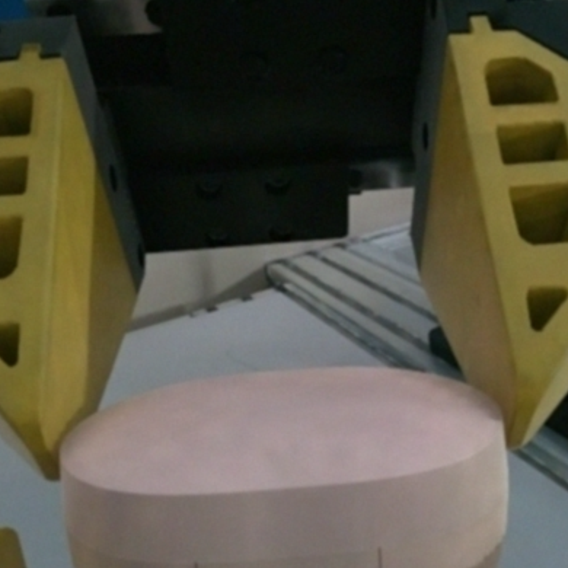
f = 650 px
* **range the pink charging case seen at 391,495 to point 484,102:** 6.1 centimeters
* **camera-to-pink charging case seen at 391,495 distance:** 7.2 centimeters
* **point 310,472 camera distance:** 7.2 centimeters
* **point 484,102 vs point 296,532 depth delta:** 2.7 centimeters
* **depth at point 294,507:** 7.1 centimeters
